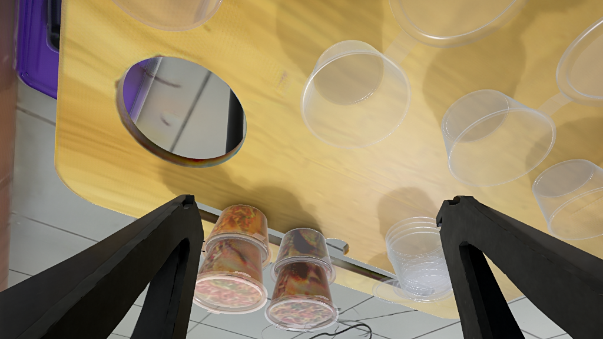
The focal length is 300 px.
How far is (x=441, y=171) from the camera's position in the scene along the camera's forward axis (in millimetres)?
214

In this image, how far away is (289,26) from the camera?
15.3cm

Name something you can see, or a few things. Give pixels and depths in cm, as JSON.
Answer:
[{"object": "filled cup", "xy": [226, 285], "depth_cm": 19.9}, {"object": "empty cup", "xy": [350, 100], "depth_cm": 17.7}]

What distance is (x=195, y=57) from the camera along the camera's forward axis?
6.46 inches

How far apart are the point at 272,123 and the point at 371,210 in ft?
0.361

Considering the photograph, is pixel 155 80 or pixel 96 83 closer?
pixel 96 83

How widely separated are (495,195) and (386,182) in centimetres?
8.5

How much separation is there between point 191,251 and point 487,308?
0.076 metres

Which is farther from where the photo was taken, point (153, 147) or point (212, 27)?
point (153, 147)

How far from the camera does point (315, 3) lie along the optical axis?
146mm

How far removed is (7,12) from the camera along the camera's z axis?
34.5 centimetres

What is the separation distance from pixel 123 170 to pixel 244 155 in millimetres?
91

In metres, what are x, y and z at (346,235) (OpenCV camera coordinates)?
(0.039, 0.058, 0.265)

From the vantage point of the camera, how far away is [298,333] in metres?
1.007

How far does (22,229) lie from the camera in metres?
0.673

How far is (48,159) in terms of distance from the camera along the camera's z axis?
52.5 centimetres

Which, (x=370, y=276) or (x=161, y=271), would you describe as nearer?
(x=161, y=271)

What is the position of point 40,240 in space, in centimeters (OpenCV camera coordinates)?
(-59.9, 16.3, 69.8)
